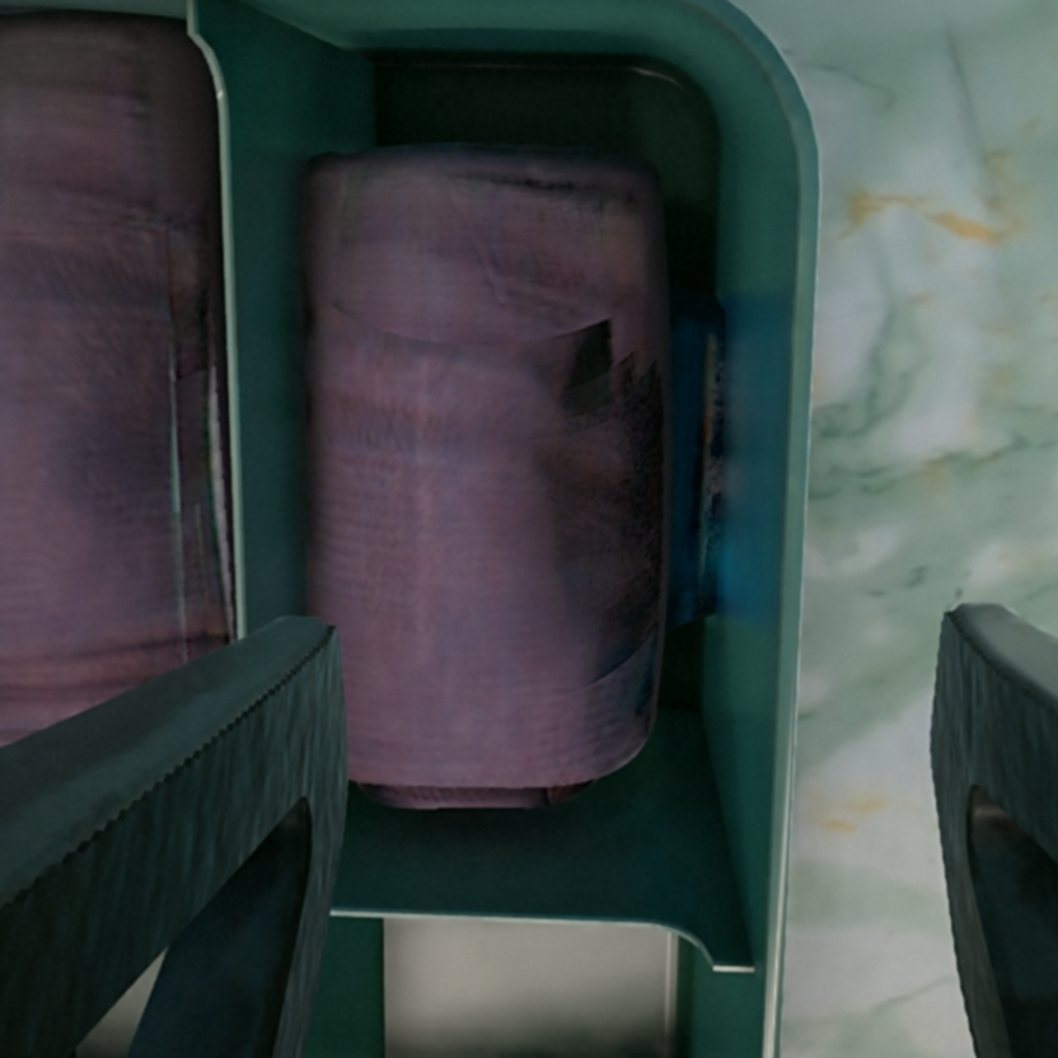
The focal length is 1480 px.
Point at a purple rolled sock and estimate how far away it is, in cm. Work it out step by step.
Pixel: (426, 567)
Edges: (484, 142), (492, 811)
Size in pixels = sqrt((492 - 484)^2 + (811 - 142)^2) = 669 px
Real size: about 8.6 cm
Distance = focal length * real size / size in pixels = 1480 * 8.6 / 669 = 19.0 cm
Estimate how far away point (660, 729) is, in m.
0.241
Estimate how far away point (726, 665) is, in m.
0.209
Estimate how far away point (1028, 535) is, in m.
0.244
